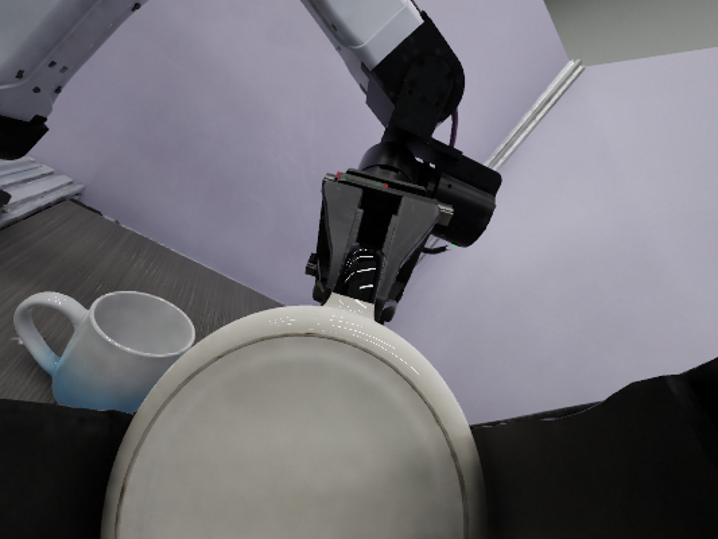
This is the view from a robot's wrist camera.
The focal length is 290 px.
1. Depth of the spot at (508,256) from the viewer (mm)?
Depth: 683 millimetres.
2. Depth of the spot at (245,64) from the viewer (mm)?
Depth: 561 millimetres.
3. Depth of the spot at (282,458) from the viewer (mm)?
Depth: 63 millimetres.
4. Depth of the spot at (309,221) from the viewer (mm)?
Depth: 743 millimetres.
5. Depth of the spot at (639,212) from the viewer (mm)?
Depth: 541 millimetres.
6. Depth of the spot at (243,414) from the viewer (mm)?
Depth: 64 millimetres.
